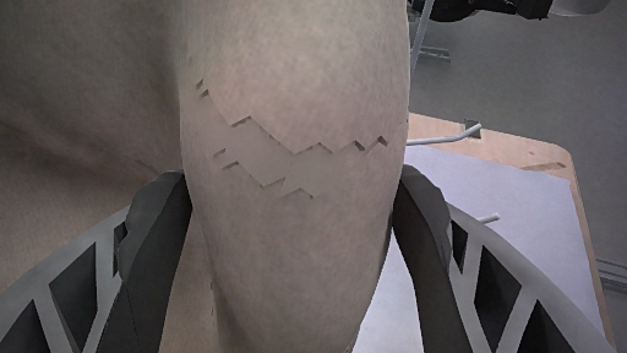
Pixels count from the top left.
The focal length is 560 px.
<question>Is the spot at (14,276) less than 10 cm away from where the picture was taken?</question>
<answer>No</answer>
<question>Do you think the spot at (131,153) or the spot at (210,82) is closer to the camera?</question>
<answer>The spot at (210,82)</answer>
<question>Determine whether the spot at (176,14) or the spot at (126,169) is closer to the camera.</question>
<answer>The spot at (176,14)</answer>
